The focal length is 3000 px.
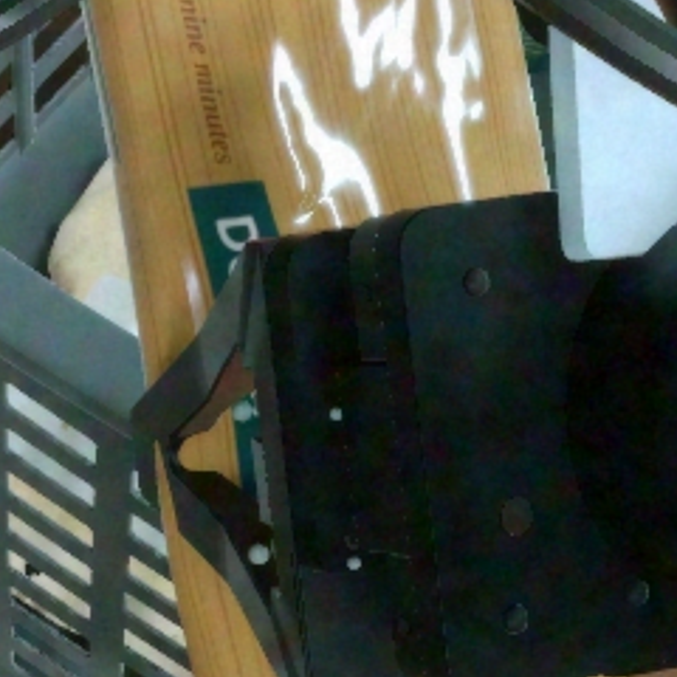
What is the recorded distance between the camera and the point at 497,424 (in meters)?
0.393

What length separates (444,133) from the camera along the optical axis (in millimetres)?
495

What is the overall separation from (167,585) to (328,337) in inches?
17.21

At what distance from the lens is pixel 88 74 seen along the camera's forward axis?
0.915 m

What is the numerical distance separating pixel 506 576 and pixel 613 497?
0.057 feet

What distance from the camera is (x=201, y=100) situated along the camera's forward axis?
1.558 ft

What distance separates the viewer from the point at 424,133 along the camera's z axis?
1.619 ft

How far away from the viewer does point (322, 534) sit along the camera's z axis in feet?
1.337

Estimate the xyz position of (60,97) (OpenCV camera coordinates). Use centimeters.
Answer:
(-8.3, -7.2, 90.5)

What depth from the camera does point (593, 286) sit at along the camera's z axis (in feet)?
1.316

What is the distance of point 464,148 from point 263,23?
0.132 feet

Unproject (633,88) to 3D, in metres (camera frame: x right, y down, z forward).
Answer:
(0.039, -0.033, 0.397)

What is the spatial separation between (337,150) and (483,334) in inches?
3.94

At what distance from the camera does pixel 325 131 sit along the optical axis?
485 mm

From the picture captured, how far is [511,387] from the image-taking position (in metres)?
0.394

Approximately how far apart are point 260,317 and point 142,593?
29.5 cm

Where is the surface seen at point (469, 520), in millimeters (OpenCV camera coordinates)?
(17, 24, 391)

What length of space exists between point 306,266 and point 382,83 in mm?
92
